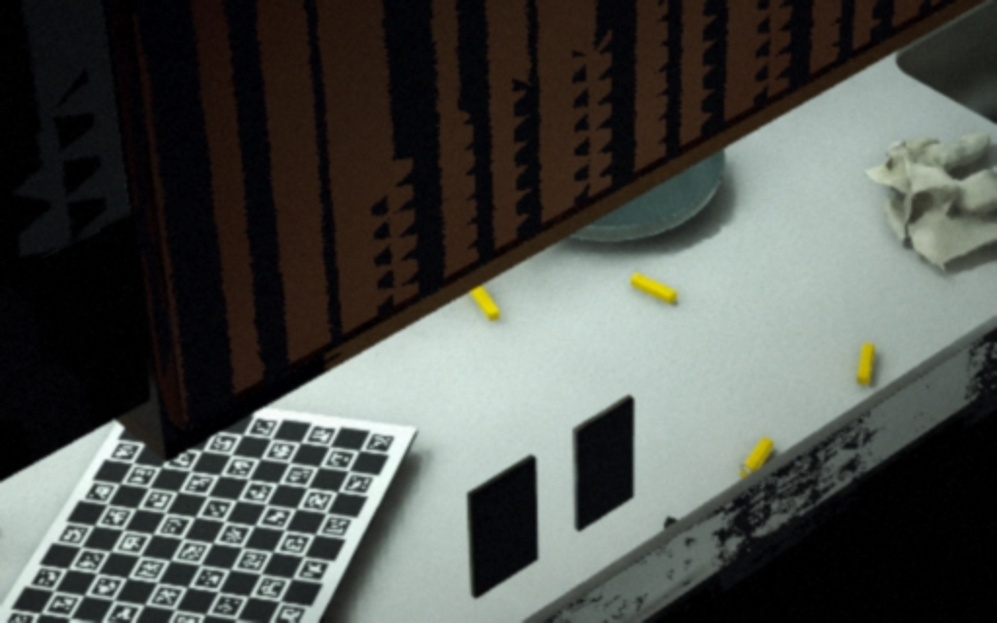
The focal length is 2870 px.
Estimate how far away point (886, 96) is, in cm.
320.9
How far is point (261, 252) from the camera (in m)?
1.98
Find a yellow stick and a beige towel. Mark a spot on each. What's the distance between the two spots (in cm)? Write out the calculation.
Yellow stick: at (641, 285), depth ~ 294.2 cm
Beige towel: at (947, 215), depth ~ 297.9 cm
Difference in the image plane ~ 32.7 cm
Depth difference = 297.9 - 294.2 = 3.7 cm
Distance = sqrt(difference in the image plane**2 + depth difference**2) = sqrt(32.7**2 + 3.7**2) = 32.9 cm
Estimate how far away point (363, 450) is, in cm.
273.0
